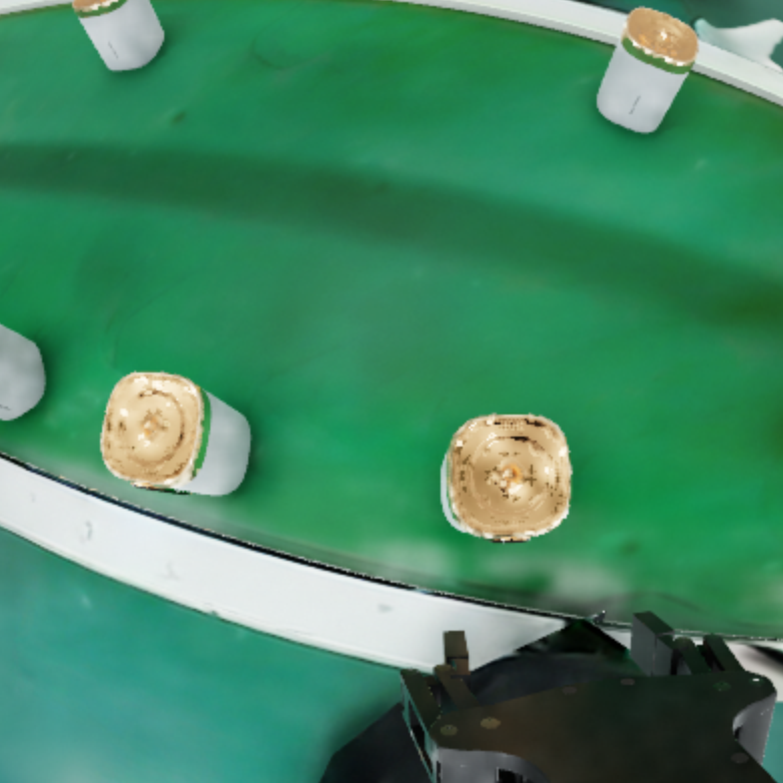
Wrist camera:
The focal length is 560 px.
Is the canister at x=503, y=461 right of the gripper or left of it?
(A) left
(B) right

A

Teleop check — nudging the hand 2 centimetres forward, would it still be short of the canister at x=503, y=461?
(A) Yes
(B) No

A

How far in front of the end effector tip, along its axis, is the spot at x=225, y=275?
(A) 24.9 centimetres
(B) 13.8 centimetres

B

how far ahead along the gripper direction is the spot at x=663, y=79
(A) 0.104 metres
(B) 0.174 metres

A

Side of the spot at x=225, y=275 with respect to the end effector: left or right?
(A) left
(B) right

A

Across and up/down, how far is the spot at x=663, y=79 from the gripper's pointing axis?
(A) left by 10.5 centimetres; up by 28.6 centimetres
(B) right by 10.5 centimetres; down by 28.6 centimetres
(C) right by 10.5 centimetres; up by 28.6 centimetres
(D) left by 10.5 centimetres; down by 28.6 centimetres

C

